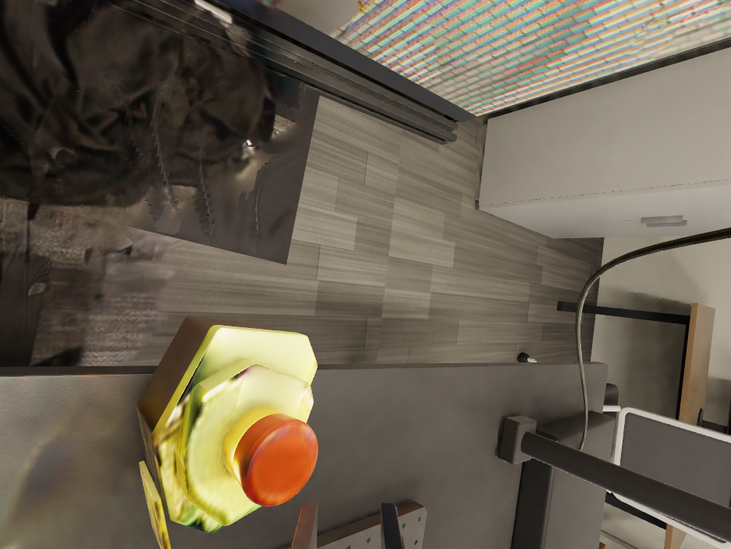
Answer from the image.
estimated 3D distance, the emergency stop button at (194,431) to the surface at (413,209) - 58.5 inches
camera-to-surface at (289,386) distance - 8.1 inches
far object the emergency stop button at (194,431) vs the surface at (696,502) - the surface at (696,502)
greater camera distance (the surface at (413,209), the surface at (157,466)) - the surface at (413,209)
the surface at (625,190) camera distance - 54.6 inches
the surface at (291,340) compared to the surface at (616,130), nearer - the surface at (291,340)
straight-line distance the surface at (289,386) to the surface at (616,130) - 66.5 inches
